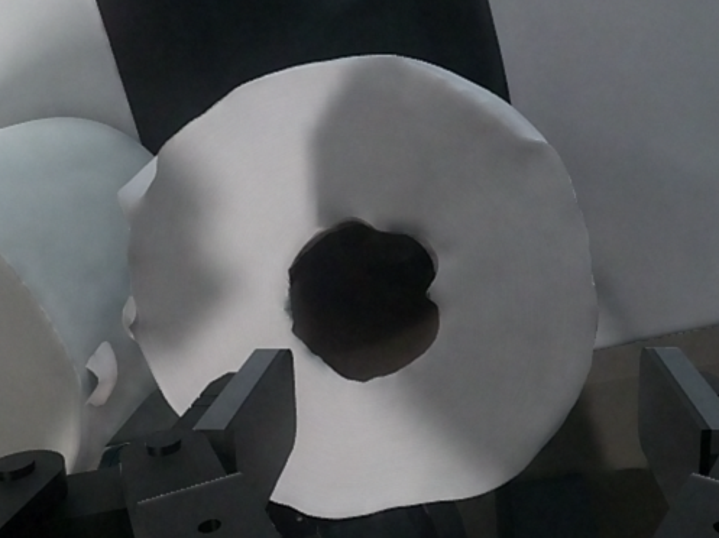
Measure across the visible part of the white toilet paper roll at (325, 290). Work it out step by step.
True size ≈ 12.9 cm
Opposite edges: (123, 324), (590, 247)
Apparent size = √((590 - 123)² + (324 - 247)²) = 473 px
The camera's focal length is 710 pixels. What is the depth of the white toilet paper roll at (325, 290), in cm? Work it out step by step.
Depth = focal length × true size / apparent size = 710 × 12.9 / 473 = 19.4 cm
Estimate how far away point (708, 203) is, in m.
0.291
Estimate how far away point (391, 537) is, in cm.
54.1
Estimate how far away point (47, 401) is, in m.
0.203
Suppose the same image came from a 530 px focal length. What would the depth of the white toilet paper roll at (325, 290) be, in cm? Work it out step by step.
Depth = focal length × true size / apparent size = 530 × 12.9 / 473 = 14.5 cm
